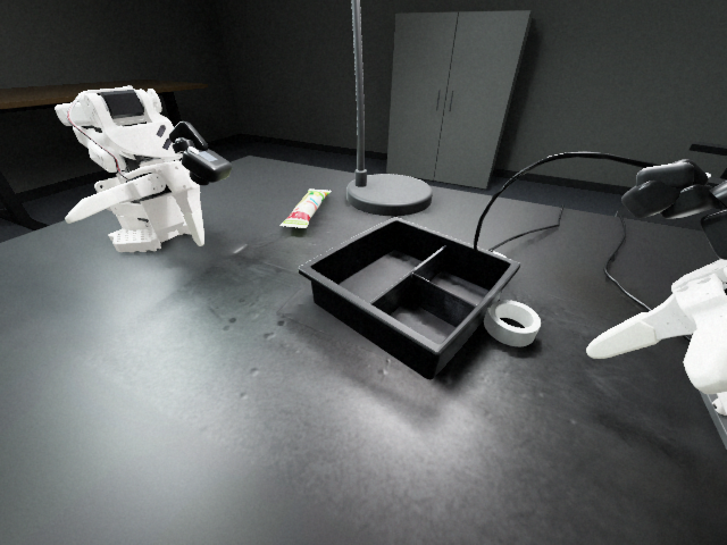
<question>How far is the white tape roll at pixel (498, 329) from where the picture was taken? Tell me briefly.</question>
<answer>Maybe 30.4 centimeters.</answer>
<question>For the desk lamp at pixel (377, 190) and the black tray at pixel (428, 307), how much farther from the camera is the first? Tell me briefly.</question>
<answer>Close to 24.0 centimeters.</answer>
<question>Check which of the spot at (553, 518) and the snack bar at pixel (299, 216) is farther from the camera. Tell me briefly.</question>
<answer>Farther: the snack bar at pixel (299, 216)</answer>
<question>Let me know the depth of the spot at (398, 329). Tell me briefly.</question>
<answer>Estimated at 25.5 centimeters.</answer>
<question>Which one is more distant from the lens: the spot at (621, 269) or the spot at (83, 318)? Tell me briefly.</question>
<answer>My answer is the spot at (621, 269).</answer>
<question>Please tell me the depth of the spot at (307, 329) as seen from the camera. Tell me briefly.</question>
<answer>About 31.7 centimeters from the camera.</answer>
<question>How far away does the spot at (521, 411) sit from the point where this was shot? Tell me briefly.</question>
<answer>The spot at (521, 411) sits about 24.9 centimeters away.</answer>
